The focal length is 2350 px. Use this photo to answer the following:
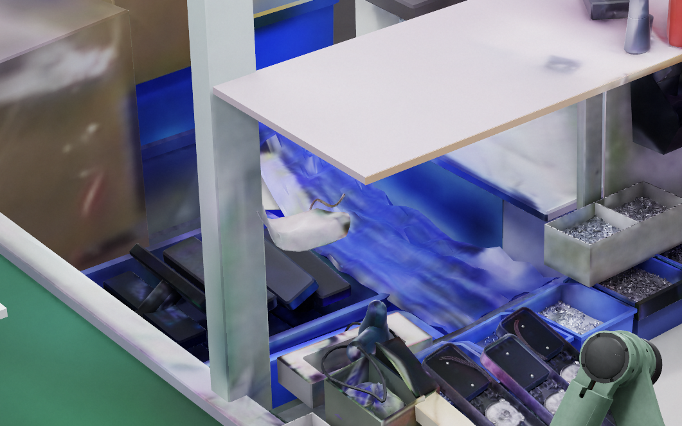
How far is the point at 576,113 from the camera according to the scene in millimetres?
3786

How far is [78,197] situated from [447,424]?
4.746 feet

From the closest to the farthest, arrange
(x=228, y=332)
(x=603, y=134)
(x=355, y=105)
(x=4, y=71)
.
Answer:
1. (x=355, y=105)
2. (x=228, y=332)
3. (x=603, y=134)
4. (x=4, y=71)

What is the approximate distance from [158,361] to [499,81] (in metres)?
0.65

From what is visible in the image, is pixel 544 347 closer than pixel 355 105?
No

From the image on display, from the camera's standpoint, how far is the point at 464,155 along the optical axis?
12.025 ft

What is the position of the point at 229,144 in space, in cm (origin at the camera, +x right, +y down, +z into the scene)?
(-13.8, -8.5, 291.7)

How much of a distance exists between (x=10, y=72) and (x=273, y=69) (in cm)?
118.2

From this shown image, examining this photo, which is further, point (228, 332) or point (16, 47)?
point (16, 47)

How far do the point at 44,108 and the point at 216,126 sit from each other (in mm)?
1228

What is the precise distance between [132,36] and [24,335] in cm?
105.9

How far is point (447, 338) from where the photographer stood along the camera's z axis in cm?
322.8

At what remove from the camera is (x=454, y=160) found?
365.1cm

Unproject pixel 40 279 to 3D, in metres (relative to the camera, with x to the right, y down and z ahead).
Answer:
(-0.436, 0.096, 3.402)

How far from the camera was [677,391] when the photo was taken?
309.4cm

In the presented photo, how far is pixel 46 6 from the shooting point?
4.16 meters

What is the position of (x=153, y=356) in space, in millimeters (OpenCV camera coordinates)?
(-255, 194, 3188)

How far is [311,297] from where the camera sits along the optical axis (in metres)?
3.95

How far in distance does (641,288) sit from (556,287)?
0.380ft

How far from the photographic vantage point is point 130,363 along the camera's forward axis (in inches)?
126.37

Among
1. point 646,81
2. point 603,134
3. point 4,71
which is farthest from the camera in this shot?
point 4,71

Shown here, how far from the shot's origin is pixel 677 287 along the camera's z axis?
10.488ft

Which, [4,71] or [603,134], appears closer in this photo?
[603,134]
